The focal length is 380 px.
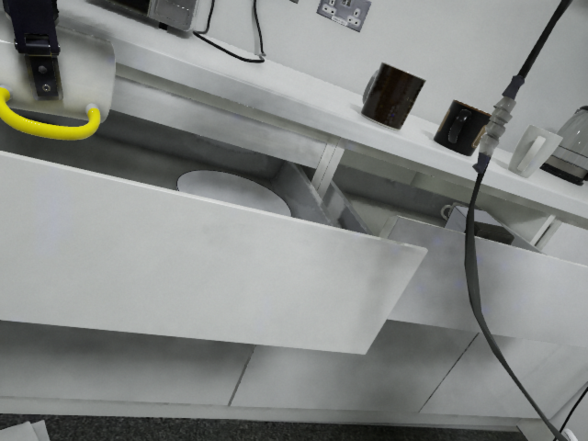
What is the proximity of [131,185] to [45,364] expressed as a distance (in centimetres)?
67.8

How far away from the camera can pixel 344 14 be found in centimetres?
108.2

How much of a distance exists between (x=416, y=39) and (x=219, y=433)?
4.227 ft

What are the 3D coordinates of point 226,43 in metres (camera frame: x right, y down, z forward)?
(-0.190, -0.498, 1.057)

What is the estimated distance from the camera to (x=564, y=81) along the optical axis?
1.347m

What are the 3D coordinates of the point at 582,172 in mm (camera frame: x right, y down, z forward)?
(931, -156, 1213)

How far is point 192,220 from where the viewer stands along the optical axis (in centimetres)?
32.4

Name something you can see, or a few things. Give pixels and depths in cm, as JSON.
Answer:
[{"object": "dark brown mug", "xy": [392, 98], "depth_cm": 67.1}, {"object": "white mug", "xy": [537, 139], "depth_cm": 75.5}]

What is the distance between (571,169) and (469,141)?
71.0 cm

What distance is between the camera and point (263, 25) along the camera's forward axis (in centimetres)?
105.4

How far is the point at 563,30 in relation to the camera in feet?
4.102

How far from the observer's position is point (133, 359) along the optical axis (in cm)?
80.5

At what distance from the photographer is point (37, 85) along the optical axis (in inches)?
12.04

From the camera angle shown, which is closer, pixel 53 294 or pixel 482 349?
pixel 53 294

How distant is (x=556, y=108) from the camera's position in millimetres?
1398

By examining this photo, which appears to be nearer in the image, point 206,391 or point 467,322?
point 467,322

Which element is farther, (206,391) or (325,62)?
(325,62)

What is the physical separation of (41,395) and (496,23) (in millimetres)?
1595
